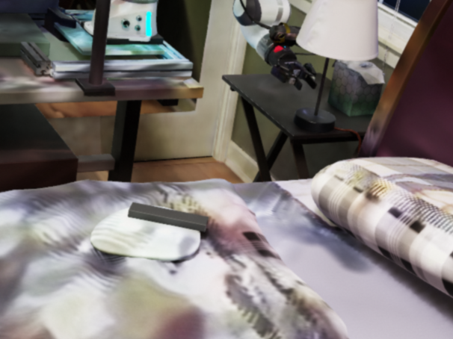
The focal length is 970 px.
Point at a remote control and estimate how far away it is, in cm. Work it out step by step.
Pixel: (173, 218)
Edges: (128, 209), (206, 224)
Apparent size = sqrt((206 - 128)^2 + (224 - 209)^2) = 79 px
Real size ≈ 17.4 cm
Depth = focal length * real size / apparent size = 970 * 17.4 / 79 = 213.6 cm
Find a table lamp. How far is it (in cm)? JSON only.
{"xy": [351, 30], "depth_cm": 258.6}
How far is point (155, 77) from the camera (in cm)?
283.0
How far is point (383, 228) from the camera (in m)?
2.04
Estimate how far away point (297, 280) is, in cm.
203.3
